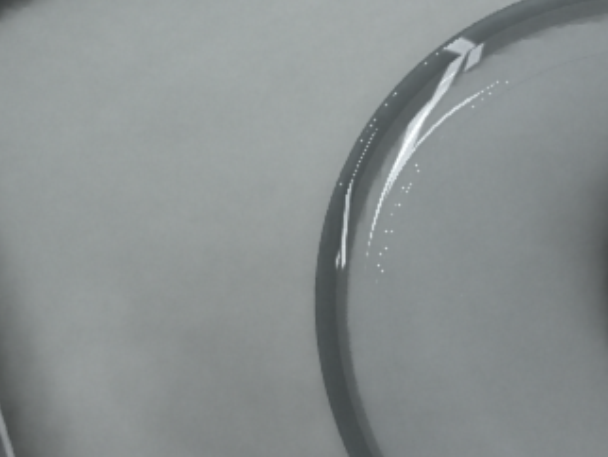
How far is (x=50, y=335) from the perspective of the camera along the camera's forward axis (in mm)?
425

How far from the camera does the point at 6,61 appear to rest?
0.47 m

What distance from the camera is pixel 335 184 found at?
17.41 inches

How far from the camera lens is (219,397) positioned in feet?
1.36

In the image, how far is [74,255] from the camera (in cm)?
43.6

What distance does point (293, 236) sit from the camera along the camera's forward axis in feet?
1.43

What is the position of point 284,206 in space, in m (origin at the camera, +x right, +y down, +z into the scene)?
(-0.007, -0.008, 0.440)

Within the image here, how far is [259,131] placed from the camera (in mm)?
451

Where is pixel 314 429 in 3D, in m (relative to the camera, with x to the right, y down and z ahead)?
(0.003, 0.065, 0.411)

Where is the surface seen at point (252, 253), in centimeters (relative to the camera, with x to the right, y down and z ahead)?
(-1.8, 0.9, 43.4)

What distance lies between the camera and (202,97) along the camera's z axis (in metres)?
0.46

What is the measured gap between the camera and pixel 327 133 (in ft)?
1.48
